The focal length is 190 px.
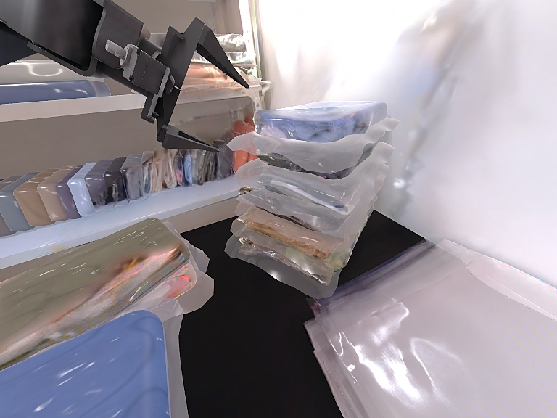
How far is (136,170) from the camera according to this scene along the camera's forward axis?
32.74 inches

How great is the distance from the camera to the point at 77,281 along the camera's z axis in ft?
0.86

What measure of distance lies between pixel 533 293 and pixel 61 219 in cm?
133.2

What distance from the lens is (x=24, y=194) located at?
698 millimetres

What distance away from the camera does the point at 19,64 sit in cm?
50.5

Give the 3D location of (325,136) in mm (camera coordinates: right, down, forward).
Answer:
(65, -101, 265)

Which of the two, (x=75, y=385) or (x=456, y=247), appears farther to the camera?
(x=456, y=247)

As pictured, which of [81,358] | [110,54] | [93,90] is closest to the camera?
[81,358]

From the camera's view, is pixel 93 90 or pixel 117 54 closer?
pixel 117 54

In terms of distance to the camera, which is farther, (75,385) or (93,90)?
(93,90)

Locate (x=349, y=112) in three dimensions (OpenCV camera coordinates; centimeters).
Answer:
(10.1, -13.7, 27.3)

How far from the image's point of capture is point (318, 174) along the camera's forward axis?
26.0cm

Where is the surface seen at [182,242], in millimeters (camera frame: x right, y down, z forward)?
(-156, 53, 312)

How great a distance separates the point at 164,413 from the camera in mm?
146

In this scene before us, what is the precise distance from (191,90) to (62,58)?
1.686ft

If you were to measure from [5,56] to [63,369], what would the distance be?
36.0 cm

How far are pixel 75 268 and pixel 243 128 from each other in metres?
0.80

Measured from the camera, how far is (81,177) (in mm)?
779

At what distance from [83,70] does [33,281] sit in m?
0.29

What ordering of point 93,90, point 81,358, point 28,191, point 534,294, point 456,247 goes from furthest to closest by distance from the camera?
point 28,191 → point 93,90 → point 456,247 → point 534,294 → point 81,358

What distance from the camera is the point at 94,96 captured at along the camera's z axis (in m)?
0.60

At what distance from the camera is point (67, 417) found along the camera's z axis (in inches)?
5.35

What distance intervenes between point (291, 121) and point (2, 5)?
11.28 inches
